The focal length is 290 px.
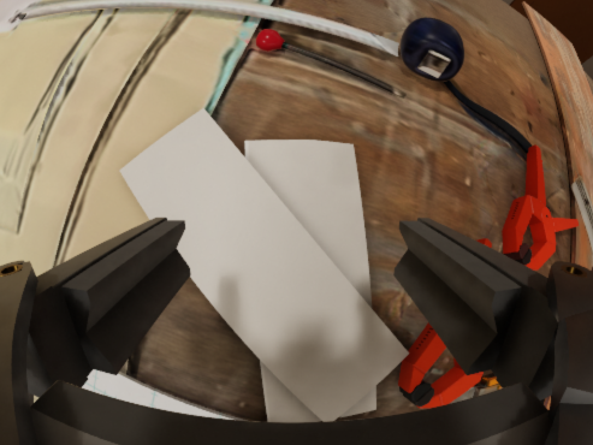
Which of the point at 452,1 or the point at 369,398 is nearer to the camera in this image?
the point at 369,398

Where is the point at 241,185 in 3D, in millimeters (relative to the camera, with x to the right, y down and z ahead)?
(-39, -26, 198)

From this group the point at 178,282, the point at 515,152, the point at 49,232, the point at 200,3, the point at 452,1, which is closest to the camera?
the point at 178,282

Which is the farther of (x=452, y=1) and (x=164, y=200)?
(x=452, y=1)

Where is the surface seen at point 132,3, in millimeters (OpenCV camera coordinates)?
(-186, -248, 220)

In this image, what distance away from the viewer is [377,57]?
0.822 feet

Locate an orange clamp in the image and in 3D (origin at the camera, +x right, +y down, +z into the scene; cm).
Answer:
(523, 206), at (22.0, -1.5, 21.8)

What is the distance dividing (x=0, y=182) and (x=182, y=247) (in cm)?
21.8

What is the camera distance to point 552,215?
0.820ft

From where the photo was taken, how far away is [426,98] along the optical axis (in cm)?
24.9

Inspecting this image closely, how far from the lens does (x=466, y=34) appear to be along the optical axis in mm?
287

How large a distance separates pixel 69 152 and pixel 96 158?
3.2cm

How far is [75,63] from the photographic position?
0.205 m

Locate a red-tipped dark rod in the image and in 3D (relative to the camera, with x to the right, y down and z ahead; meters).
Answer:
(271, 37), at (-0.023, -0.163, 0.217)

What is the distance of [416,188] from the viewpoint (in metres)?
0.227

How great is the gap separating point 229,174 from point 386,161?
0.128 meters

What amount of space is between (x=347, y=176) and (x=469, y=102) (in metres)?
0.179

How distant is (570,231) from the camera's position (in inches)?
9.92

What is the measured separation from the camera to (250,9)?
0.765 ft

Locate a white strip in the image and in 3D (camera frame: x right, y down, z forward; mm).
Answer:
(338, 215), at (31, -5, 208)
